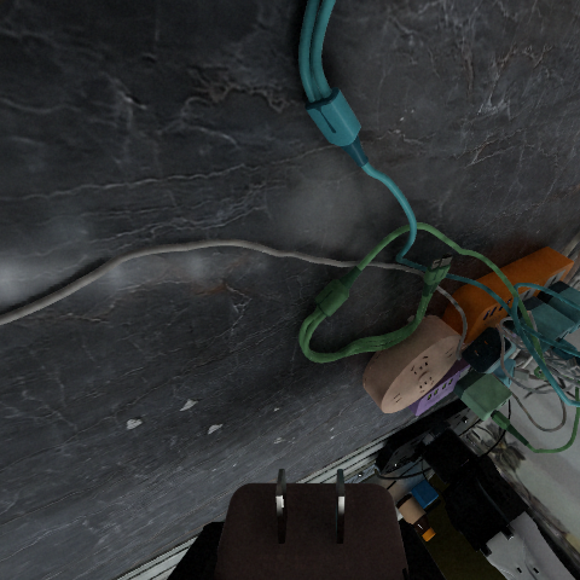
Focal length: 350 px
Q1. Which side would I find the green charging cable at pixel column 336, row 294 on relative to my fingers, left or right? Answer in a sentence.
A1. For the green charging cable at pixel column 336, row 294, it's right.

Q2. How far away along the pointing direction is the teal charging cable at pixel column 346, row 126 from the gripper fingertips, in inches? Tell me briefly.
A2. About 3.1 inches.

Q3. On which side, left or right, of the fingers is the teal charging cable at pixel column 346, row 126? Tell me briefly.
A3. I'm going with right.

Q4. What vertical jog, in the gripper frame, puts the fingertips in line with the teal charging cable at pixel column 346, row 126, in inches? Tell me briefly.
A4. Target offset 4.2 inches up.

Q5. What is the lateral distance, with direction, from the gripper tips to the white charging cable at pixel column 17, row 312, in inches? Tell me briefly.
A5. It's 4.0 inches to the left.

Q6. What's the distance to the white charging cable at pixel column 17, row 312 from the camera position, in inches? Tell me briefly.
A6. Approximately 4.8 inches.

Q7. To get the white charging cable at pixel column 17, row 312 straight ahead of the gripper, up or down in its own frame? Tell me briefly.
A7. Go up.

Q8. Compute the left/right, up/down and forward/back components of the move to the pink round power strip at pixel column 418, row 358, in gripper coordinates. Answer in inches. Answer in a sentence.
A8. Shift 3.3 inches to the right, 2.2 inches down and 7.7 inches forward.

